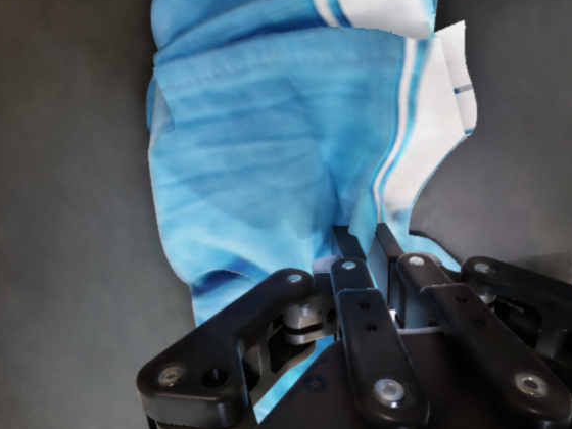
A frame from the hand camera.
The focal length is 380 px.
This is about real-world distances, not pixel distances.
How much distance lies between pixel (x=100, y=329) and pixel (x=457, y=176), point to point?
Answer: 21.1 cm
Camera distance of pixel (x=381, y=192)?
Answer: 15.6 cm
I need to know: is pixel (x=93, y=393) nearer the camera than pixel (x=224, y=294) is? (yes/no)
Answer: No
